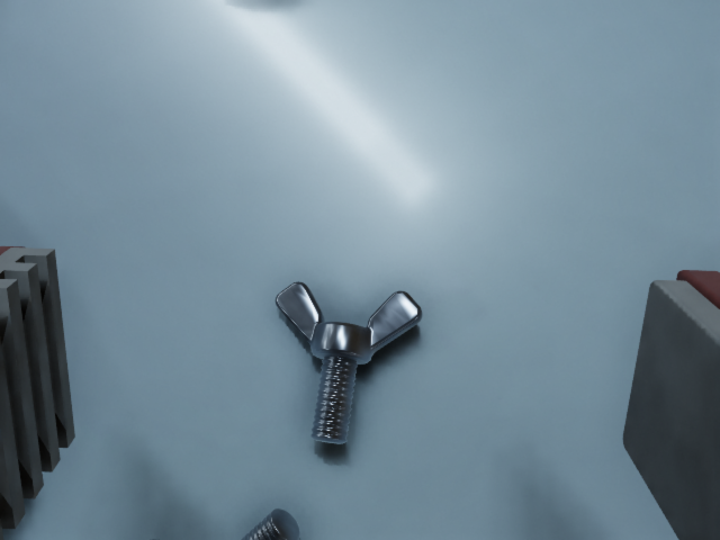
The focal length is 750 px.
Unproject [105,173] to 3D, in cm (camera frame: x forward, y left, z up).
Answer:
(13.1, 4.5, 1.7)

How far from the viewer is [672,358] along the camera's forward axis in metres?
0.065

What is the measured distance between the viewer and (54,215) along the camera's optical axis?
0.426 feet

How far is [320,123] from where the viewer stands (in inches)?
5.26

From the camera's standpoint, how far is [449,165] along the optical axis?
0.133 metres

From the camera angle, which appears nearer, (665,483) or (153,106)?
(665,483)

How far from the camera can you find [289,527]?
111 millimetres

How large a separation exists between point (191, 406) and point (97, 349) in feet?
0.062

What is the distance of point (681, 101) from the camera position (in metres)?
0.135

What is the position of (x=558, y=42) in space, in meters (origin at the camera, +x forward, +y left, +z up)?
(0.137, -0.036, 0.042)

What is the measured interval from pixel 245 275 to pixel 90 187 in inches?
1.24

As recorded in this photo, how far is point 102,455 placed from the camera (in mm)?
123

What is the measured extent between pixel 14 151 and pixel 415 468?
0.088 metres

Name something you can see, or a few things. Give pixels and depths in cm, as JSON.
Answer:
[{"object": "silver wing screw", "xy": [396, 312], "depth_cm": 12.1}]

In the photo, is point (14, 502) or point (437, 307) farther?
point (437, 307)

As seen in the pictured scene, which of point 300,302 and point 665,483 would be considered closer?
point 665,483

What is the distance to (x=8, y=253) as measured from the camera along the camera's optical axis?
0.067 m
